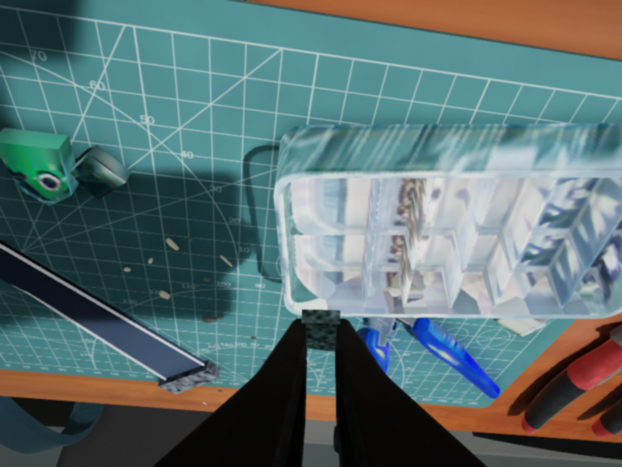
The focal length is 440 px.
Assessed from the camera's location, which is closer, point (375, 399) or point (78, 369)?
point (375, 399)

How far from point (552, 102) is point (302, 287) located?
4.22 inches

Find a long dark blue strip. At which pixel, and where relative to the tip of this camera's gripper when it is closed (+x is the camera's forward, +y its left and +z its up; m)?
[183, 383], offset (0.131, 0.076, -0.058)

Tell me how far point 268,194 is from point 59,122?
2.77 inches

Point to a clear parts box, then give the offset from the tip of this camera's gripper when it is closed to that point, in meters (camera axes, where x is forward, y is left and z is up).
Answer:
(466, 253), offset (0.030, -0.050, 0.021)

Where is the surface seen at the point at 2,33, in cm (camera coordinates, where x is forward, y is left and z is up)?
(11.9, 8.4, 5.4)

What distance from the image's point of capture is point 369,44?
0.390 ft

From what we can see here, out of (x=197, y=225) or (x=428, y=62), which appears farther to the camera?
(x=197, y=225)

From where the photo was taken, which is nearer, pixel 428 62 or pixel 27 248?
pixel 428 62

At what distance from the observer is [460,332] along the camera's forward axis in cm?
21.8

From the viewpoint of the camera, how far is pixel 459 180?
5.74 inches

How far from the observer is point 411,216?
0.152 m

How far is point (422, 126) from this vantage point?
135 millimetres

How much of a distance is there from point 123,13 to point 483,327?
0.647 feet

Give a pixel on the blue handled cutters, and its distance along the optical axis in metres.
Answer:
(423, 330), 0.200 metres

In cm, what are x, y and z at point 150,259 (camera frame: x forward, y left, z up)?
(18.2, 6.7, -1.1)

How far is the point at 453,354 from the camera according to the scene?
0.689ft

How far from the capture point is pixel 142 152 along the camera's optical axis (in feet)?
0.477

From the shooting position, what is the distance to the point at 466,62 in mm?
122

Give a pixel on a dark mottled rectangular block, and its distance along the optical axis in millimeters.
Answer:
[321, 321], 109 millimeters

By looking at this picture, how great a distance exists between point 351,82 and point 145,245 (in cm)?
10.6
